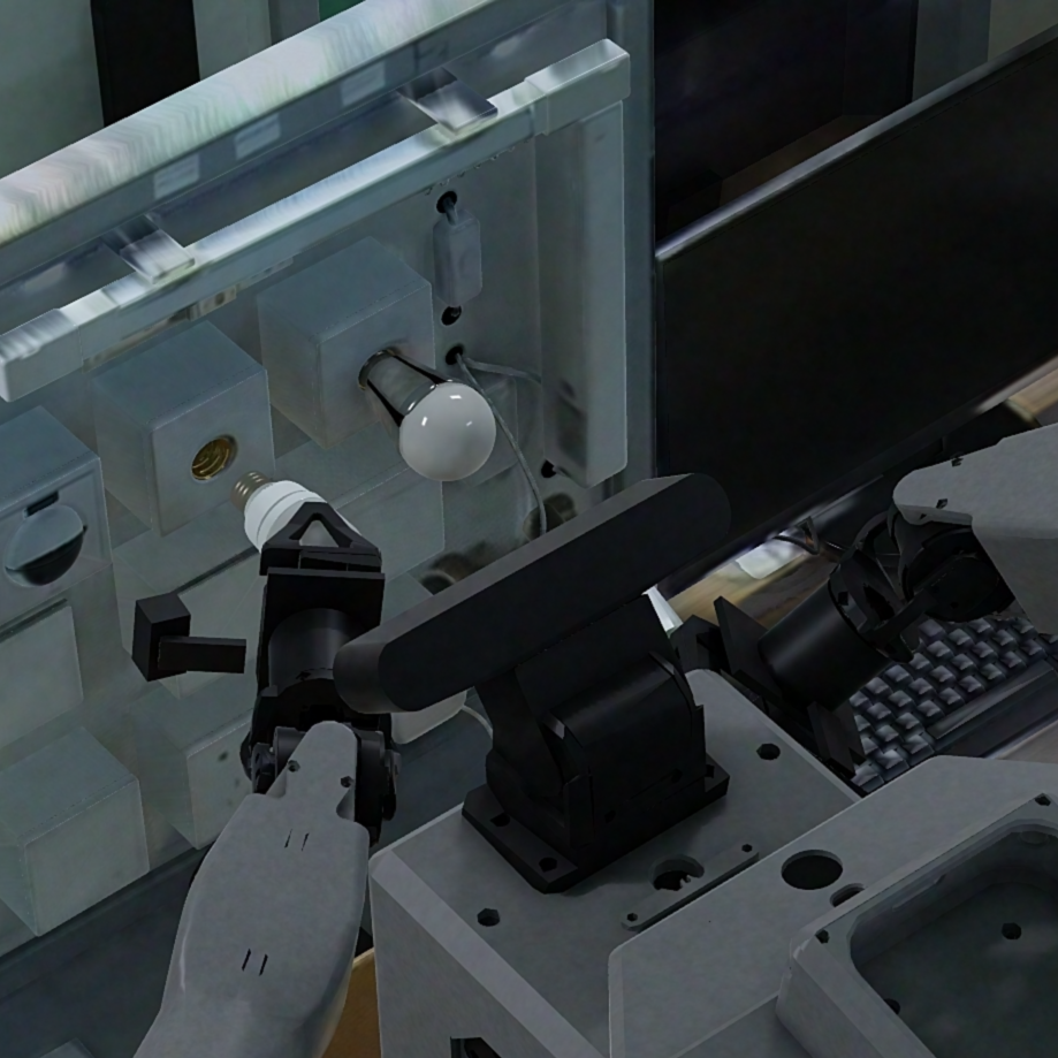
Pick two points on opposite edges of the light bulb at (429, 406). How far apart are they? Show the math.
True size ≈ 5.4 cm
Edge pixels: (393, 443), (458, 378)
Size in pixels = √((458 − 393)² + (443 − 378)²) = 92 px
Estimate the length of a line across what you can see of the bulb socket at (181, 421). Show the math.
True size ≈ 10.4 cm
Edge pixels: (145, 351), (224, 503)
Size in pixels = √((224 − 145)² + (503 − 351)²) = 171 px
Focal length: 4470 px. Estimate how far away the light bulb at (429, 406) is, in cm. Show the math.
Distance = focal length × true size / size in pixels = 4470 × 5.4 / 92 = 262.4 cm
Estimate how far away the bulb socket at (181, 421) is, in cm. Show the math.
Distance = focal length × true size / size in pixels = 4470 × 10.4 / 171 = 271.9 cm
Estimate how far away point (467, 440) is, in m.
2.629
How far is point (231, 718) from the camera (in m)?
2.805
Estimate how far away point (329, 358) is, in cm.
265.7
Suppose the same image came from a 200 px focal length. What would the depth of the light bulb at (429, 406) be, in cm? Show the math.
Distance = focal length × true size / size in pixels = 200 × 5.4 / 92 = 11.7 cm
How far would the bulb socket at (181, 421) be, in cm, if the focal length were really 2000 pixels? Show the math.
Distance = focal length × true size / size in pixels = 2000 × 10.4 / 171 = 121.6 cm
